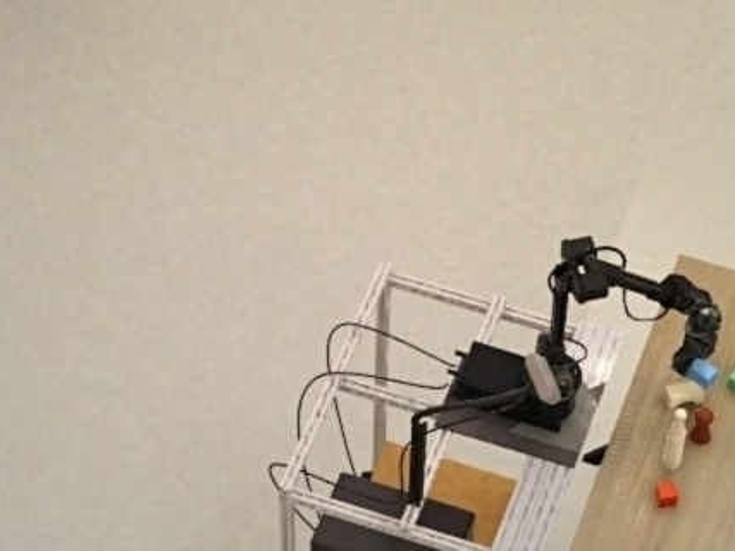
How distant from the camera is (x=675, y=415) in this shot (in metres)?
4.177

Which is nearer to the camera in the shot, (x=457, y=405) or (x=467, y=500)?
(x=457, y=405)

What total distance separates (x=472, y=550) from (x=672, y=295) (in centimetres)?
52.4

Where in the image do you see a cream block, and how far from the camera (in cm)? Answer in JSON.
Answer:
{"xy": [673, 398], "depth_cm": 433.7}

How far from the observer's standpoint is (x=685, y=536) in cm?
420.7

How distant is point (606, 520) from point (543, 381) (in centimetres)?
37.6

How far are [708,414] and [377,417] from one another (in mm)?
831

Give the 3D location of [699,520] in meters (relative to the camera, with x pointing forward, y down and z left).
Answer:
(4.225, 0.399, -0.540)

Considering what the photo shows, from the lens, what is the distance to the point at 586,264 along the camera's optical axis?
13.257 ft

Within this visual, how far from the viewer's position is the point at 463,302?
14.826ft

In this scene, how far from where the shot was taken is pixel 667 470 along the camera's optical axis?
4284 millimetres

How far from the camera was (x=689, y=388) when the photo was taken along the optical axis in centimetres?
435.1

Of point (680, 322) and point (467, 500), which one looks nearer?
point (680, 322)

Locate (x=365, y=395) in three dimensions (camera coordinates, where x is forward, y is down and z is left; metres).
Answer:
(4.411, 0.203, 0.003)

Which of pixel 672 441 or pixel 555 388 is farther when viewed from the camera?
pixel 672 441

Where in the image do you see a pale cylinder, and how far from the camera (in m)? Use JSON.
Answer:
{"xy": [670, 458], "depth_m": 4.263}

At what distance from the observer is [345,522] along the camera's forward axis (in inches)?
177.37

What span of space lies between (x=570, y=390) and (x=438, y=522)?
425 millimetres

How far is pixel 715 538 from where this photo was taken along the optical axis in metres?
4.206
